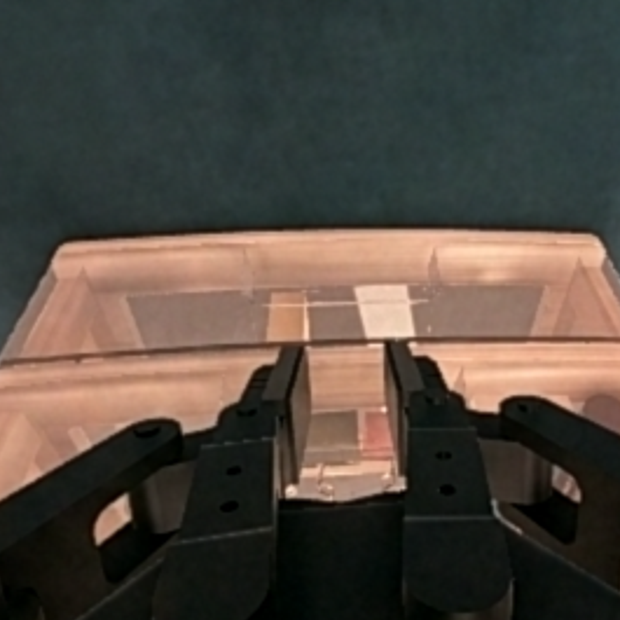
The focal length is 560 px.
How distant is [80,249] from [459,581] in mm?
195

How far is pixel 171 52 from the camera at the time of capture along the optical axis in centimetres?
17.6

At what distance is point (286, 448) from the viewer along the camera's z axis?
4.96 inches

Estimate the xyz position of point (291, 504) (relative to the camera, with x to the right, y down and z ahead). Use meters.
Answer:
(-0.001, 0.031, 0.090)

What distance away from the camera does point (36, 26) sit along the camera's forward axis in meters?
0.174

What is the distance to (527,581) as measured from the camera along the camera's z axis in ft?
0.219

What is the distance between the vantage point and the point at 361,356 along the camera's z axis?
16.8 cm

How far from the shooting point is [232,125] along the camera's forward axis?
0.190 metres

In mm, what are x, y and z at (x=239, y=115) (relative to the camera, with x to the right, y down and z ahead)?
(-19, -63, 188)

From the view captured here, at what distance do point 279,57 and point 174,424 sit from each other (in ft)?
0.382

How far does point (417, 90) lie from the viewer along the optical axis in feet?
0.582

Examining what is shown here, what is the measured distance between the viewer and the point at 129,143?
198 millimetres

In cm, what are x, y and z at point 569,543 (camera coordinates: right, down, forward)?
(4.9, 4.3, 9.6)

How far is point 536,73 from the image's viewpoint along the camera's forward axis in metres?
0.171
